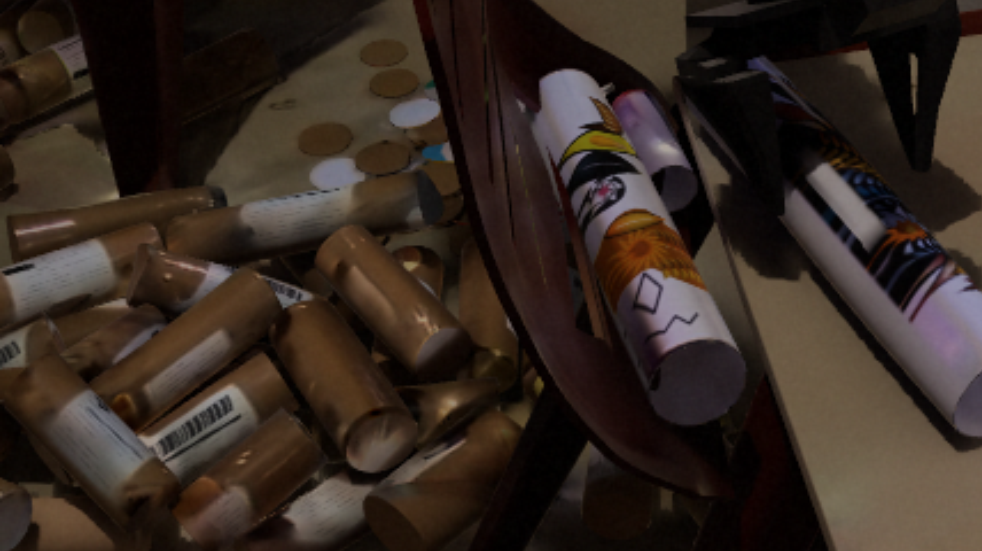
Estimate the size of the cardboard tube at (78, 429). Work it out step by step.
True span ≈ 13.8 cm
Endpoints: (23, 372), (159, 514)
Apparent span = sqrt((159 - 23)^2 + (514 - 372)^2) = 197 px
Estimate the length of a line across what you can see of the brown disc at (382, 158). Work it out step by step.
True span ≈ 5.3 cm
Endpoints: (356, 158), (412, 158)
Apparent span = 412 - 356 = 56 px
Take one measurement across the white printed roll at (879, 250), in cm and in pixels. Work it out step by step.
True span ≈ 5.1 cm
Endpoints: (835, 290), (917, 218)
Apparent span = sqrt((917 - 835)^2 + (290 - 218)^2) = 109 px
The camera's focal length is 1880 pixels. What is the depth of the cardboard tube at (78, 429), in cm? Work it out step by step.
Distance = focal length * true span / apparent span = 1880 * 13.8 / 197 = 131.7 cm
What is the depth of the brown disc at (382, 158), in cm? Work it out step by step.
Distance = focal length * true span / apparent span = 1880 * 5.3 / 56 = 177.9 cm
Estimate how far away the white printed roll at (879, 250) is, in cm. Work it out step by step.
Distance = focal length * true span / apparent span = 1880 * 5.1 / 109 = 88.0 cm
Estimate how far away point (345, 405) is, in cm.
134.3
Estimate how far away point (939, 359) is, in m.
0.83
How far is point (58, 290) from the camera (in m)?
1.50
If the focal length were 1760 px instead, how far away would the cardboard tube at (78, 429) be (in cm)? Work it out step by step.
Distance = focal length * true span / apparent span = 1760 * 13.8 / 197 = 123.3 cm
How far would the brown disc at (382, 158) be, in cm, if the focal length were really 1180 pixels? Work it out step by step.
Distance = focal length * true span / apparent span = 1180 * 5.3 / 56 = 111.7 cm
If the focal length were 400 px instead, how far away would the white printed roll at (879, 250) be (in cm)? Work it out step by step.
Distance = focal length * true span / apparent span = 400 * 5.1 / 109 = 18.7 cm
